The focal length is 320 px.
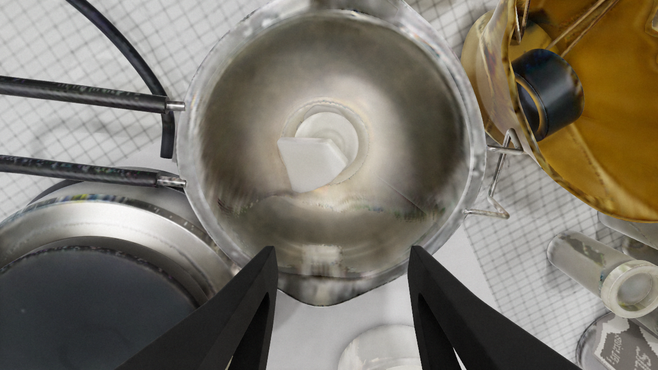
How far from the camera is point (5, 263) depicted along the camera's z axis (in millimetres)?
130

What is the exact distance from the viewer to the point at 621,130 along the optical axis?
0.164 meters

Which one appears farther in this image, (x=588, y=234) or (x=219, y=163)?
(x=588, y=234)

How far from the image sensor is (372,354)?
0.690ft

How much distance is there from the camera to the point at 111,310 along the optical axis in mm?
127

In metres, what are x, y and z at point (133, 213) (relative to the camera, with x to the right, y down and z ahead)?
(-0.079, 0.012, 0.130)

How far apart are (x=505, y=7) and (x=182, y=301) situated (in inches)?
6.93

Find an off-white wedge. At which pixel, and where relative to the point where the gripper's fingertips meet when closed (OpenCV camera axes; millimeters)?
[315,160], offset (-11, -38, 53)

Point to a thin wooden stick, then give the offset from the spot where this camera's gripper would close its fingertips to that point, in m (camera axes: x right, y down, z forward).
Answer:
[560, 37], offset (0.110, -0.099, 0.049)

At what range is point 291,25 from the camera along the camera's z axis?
125 millimetres

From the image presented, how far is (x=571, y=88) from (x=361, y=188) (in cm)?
11.0

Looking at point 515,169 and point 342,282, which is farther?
point 515,169

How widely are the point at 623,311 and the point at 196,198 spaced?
234 mm

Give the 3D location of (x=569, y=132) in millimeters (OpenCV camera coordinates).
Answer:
(140, -30, 186)

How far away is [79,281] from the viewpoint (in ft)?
0.404

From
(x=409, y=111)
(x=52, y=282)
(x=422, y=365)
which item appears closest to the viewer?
(x=422, y=365)

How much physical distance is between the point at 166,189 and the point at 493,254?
0.688ft

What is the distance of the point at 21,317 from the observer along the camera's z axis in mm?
126

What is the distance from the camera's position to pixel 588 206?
21.8 centimetres
